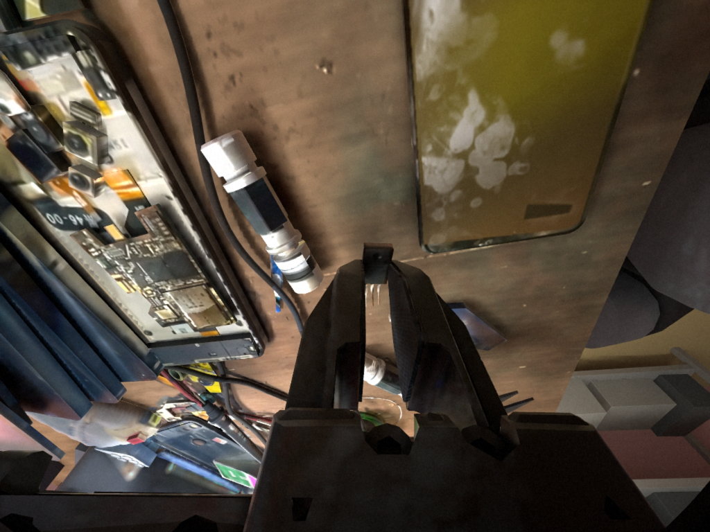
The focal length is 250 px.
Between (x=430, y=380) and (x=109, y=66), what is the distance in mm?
135

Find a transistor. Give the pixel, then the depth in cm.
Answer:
(377, 253), 9.9 cm

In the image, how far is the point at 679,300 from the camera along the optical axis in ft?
0.591

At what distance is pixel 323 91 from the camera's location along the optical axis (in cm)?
9.1

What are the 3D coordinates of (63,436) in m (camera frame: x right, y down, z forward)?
(-0.290, 0.170, 0.252)

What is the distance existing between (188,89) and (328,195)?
0.194ft

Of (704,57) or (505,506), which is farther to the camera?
(704,57)

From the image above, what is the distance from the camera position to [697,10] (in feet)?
0.256

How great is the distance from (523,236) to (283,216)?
0.356 feet

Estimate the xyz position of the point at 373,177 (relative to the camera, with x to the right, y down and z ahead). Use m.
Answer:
(0.008, -0.037, 0.108)

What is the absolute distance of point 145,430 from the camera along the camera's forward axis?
0.209 meters

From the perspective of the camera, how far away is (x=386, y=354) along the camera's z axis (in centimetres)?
17.2

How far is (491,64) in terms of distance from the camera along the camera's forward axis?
8.3 cm

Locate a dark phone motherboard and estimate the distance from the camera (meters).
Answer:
(157, 279), 0.125 meters

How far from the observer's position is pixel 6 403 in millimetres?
138

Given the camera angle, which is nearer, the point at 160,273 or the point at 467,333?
the point at 467,333

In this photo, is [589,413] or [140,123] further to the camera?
[589,413]

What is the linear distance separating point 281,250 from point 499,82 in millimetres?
100

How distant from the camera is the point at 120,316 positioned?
14.7 centimetres
